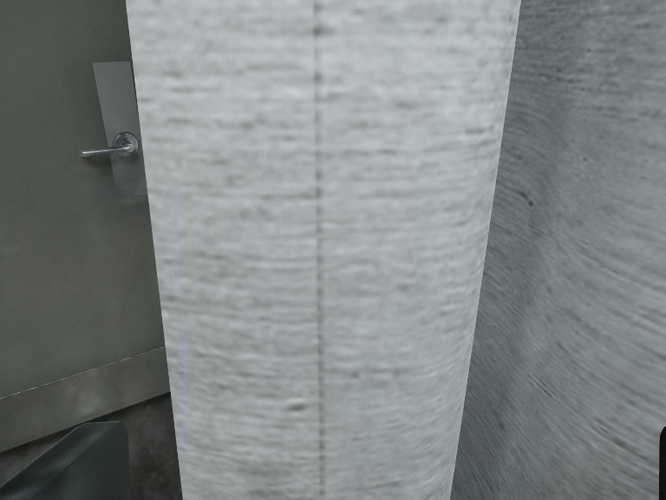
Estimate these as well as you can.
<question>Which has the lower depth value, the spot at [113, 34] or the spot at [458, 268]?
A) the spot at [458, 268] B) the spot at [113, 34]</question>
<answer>A) the spot at [458, 268]</answer>
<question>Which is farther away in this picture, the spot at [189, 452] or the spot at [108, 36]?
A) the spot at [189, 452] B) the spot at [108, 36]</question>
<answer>B) the spot at [108, 36]</answer>
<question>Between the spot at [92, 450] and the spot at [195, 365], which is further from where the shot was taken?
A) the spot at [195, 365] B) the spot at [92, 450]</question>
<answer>A) the spot at [195, 365]</answer>
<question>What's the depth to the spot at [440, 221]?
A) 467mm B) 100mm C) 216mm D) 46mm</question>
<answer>B) 100mm</answer>
